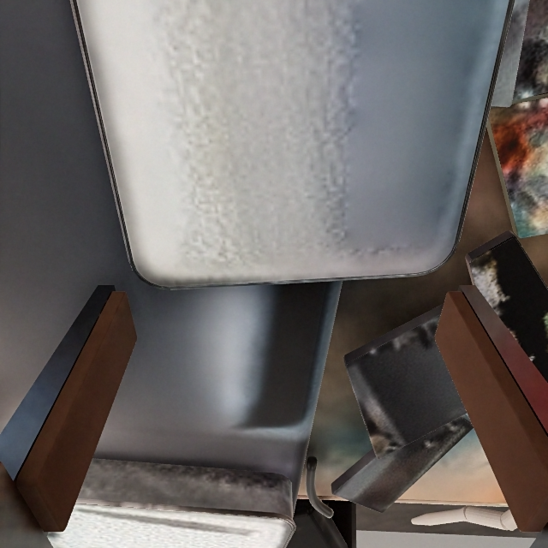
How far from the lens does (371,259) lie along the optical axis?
0.101 m

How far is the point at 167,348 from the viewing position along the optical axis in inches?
4.73

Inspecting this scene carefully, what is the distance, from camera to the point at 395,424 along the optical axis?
0.488 ft

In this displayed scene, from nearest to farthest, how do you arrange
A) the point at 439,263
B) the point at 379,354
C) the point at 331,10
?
the point at 331,10
the point at 439,263
the point at 379,354

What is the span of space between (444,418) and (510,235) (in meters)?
0.069

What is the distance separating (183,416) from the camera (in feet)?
0.446

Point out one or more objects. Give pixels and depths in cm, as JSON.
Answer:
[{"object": "white cable", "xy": [451, 515], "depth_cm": 24.8}]

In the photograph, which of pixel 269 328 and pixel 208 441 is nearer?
pixel 269 328

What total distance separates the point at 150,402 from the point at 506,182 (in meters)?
0.121

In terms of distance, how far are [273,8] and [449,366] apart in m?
0.081

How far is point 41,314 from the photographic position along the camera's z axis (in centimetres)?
11.4

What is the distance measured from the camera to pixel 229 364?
12.3cm

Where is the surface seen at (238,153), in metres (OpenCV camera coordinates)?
(-0.007, -0.024, 0.087)

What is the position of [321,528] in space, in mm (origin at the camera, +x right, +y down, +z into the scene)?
(95, 508, 871)

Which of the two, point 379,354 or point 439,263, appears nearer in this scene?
point 439,263

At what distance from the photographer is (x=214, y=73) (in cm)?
7.9

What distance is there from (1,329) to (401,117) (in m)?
0.112

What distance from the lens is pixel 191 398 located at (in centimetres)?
13.1
